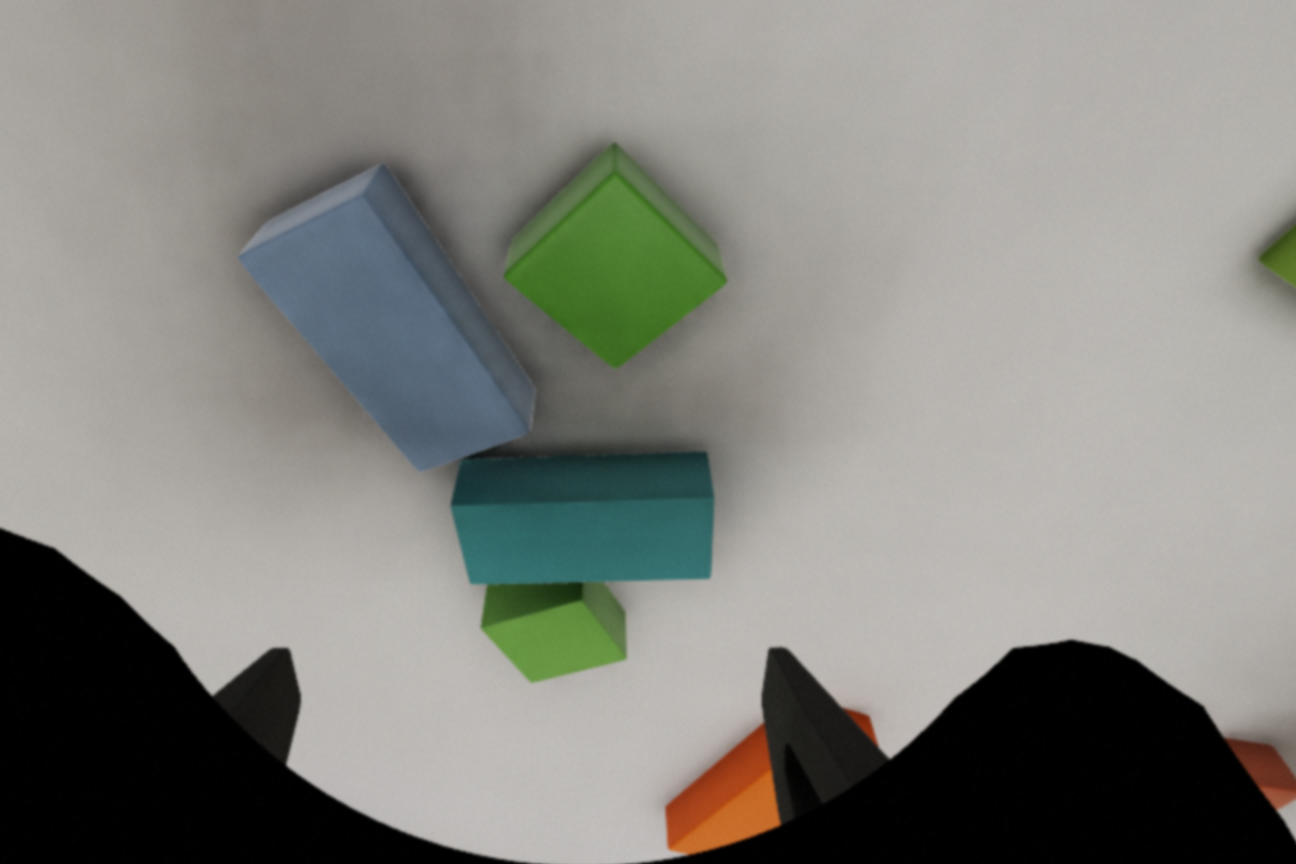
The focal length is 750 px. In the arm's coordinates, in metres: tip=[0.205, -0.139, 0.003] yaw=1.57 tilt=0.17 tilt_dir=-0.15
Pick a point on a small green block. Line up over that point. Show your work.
Small green block: at (597, 284)
Where the gripper would land: (544, 508)
Offset right in the image ≈ 0.011 m
Offset up in the image ≈ 0.057 m
Image right, in the arm's axes = (cos(yaw), sin(yaw)) = (cos(1.57), sin(1.57)) = (0.001, 1.000)
Image up, in the arm's axes = (-sin(yaw), cos(yaw)) = (-1.000, 0.001)
Move = offset right × image right + offset up × image up = 0.011 × (0.001, 1.000) + 0.057 × (-1.000, 0.001) = (-0.057, 0.011) m
Target = tip + move = (0.205, -0.139) + (-0.057, 0.011) = (0.148, -0.128) m
Distance to move = √((-0.057)² + 0.011²) = 0.058 m
Lined up to begin with (within 0.02 m)? 0.058 ≥ 0.02, so no
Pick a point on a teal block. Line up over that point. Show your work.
Teal block: at (648, 535)
Where the gripper would land: (544, 508)
Offset right in the image ≈ 0.023 m
Offset up in the image ≈ -0.008 m
Image right, in the arm's axes = (cos(yaw), sin(yaw)) = (cos(1.57), sin(1.57)) = (0.001, 1.000)
Image up, in the arm's axes = (-sin(yaw), cos(yaw)) = (-1.000, 0.001)
Move = offset right × image right + offset up × image up = 0.023 × (0.001, 1.000) + (-0.008) × (-1.000, 0.001) = (0.008, 0.023) m
Target = tip + move = (0.205, -0.139) + (0.008, 0.023) = (0.213, -0.116) m
Distance to move = √(0.008² + 0.023²) = 0.024 m
Lined up to begin with (within 0.02 m)? 0.024 ≥ 0.02, so no
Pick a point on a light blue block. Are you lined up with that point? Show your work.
Light blue block: at (341, 244)
Where the gripper would land: (544, 508)
Offset right in the image ≈ -0.033 m
Offset up in the image ≈ 0.065 m
Image right, in the arm's axes = (cos(yaw), sin(yaw)) = (cos(1.57), sin(1.57)) = (0.001, 1.000)
Image up, in the arm's axes = (-sin(yaw), cos(yaw)) = (-1.000, 0.001)
Move = offset right × image right + offset up × image up = -0.033 × (0.001, 1.000) + 0.065 × (-1.000, 0.001) = (-0.065, -0.033) m
Target = tip + move = (0.205, -0.139) + (-0.065, -0.033) = (0.140, -0.172) m
Distance to move = √((-0.065)² + (-0.033)²) = 0.073 m
Lined up (within 0.02 m)? 0.073 ≥ 0.02, so no
